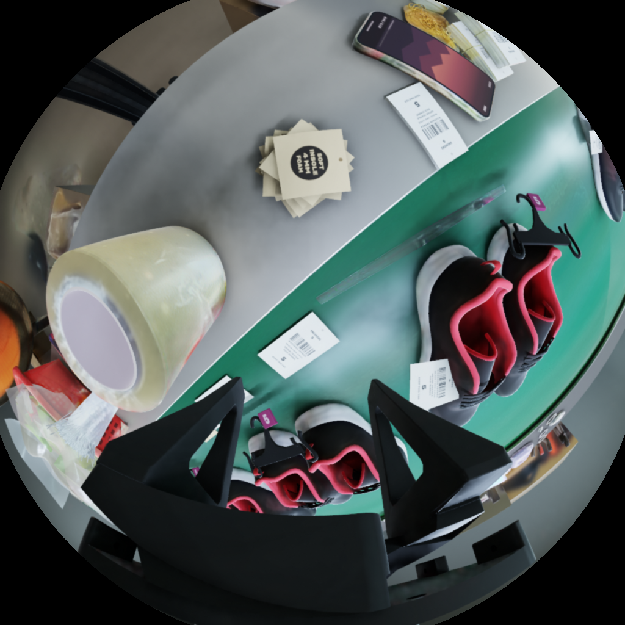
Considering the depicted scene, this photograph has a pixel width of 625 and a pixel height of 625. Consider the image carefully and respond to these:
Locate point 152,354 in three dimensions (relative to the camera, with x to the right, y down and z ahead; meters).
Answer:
(-0.078, 0.020, 0.093)

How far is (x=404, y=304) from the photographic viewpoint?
23.6 cm

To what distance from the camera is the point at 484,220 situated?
19.8 cm

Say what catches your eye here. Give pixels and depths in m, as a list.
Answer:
- smartphone (481,113): 0.119 m
- beige card (324,166): 0.137 m
- white barcode tag (301,346): 0.247 m

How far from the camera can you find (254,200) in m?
0.17

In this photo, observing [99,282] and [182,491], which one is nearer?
[182,491]

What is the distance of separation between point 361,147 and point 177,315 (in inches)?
7.24

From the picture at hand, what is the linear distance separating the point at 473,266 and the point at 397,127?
0.450ft

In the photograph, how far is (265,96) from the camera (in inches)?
5.13

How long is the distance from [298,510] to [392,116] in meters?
0.64

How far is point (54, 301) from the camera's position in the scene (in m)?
0.08

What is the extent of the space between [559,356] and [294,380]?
60.3 cm

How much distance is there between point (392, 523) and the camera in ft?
0.21

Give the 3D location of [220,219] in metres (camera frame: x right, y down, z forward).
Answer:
(-0.078, -0.079, 0.174)

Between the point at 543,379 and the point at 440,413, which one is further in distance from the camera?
the point at 543,379

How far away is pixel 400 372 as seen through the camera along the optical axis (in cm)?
27.5

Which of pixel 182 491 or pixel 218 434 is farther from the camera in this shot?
pixel 218 434

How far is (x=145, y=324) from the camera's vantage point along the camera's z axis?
86mm
